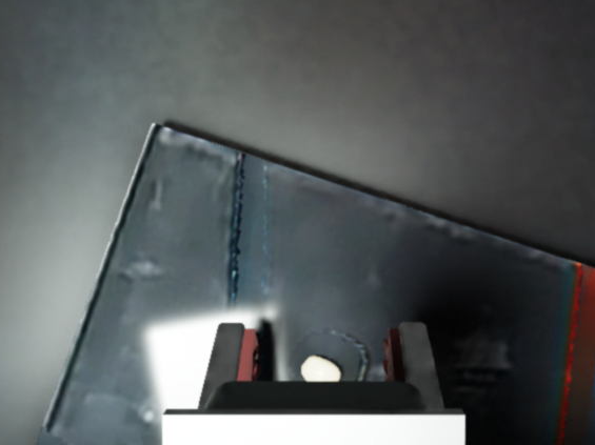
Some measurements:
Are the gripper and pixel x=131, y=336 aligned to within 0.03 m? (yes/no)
no
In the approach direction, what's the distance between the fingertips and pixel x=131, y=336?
2 cm in the pointing direction.
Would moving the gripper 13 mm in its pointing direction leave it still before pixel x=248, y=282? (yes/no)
yes
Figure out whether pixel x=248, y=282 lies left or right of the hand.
I'm going with left.
